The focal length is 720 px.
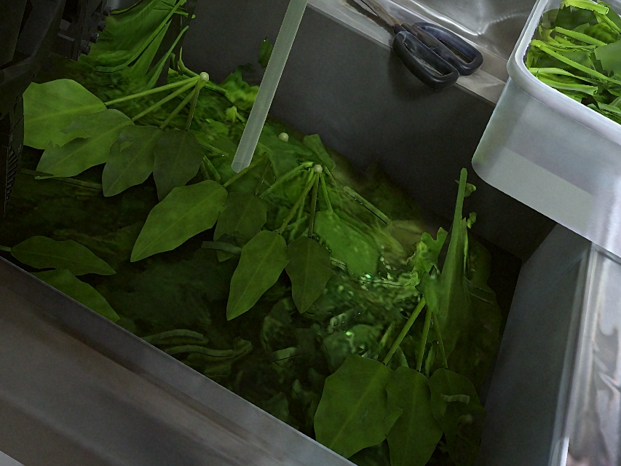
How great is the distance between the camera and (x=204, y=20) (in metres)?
0.720

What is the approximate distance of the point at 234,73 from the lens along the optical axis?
2.418 ft

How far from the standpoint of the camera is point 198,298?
0.552 meters

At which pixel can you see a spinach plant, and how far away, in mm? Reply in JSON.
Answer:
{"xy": [186, 213], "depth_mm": 597}

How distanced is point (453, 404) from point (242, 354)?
161 millimetres

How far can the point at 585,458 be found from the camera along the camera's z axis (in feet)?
1.313

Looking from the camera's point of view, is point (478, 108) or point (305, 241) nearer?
point (305, 241)

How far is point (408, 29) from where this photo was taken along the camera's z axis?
2.229ft

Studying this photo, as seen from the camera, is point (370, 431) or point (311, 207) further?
point (311, 207)

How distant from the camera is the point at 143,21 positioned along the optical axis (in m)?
0.706

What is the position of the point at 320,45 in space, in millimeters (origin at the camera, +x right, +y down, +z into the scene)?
(10, -178, 688)

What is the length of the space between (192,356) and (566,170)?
0.296 m

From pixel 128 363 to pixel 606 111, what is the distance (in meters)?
0.422

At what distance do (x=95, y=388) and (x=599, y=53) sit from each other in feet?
1.508

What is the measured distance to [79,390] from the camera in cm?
31.5

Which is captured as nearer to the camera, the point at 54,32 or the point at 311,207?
the point at 54,32

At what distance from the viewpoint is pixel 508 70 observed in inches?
19.68

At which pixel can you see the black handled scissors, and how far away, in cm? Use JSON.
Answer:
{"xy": [448, 62], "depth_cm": 67.1}

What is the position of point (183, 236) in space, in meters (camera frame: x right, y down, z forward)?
(-0.101, 0.003, 0.576)
